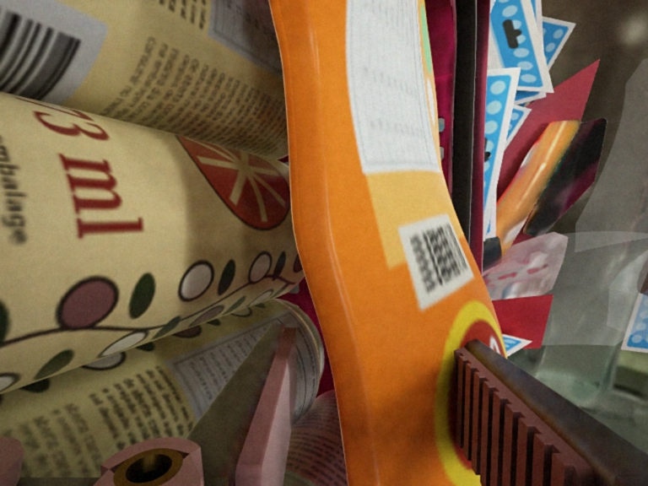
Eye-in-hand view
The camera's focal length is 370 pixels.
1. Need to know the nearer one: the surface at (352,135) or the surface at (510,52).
the surface at (352,135)
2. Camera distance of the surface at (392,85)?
9.3cm
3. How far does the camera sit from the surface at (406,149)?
9.4cm
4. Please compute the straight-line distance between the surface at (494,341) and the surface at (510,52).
23.3cm
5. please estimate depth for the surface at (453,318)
8.4cm
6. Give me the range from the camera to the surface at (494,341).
9.4cm
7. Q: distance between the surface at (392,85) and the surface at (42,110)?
7.8cm
